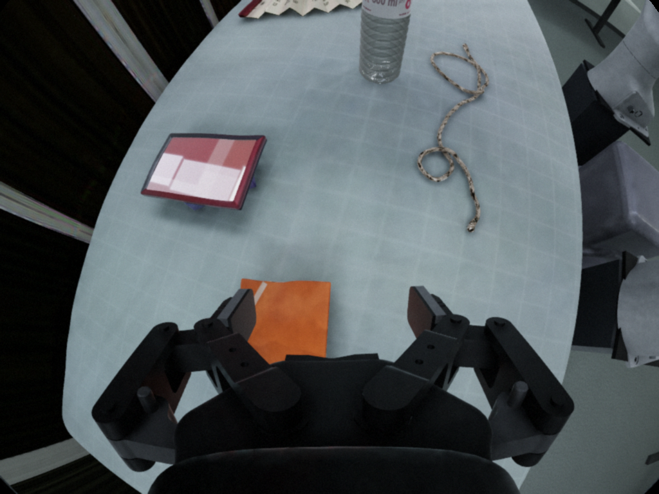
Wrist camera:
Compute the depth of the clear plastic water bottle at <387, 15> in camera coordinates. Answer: 22.7 cm
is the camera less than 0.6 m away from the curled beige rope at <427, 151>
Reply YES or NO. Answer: YES
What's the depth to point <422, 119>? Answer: 33.0 cm
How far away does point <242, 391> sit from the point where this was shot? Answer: 6.0 cm
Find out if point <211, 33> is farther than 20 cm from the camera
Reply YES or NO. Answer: YES
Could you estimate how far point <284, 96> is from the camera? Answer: 35.1 cm
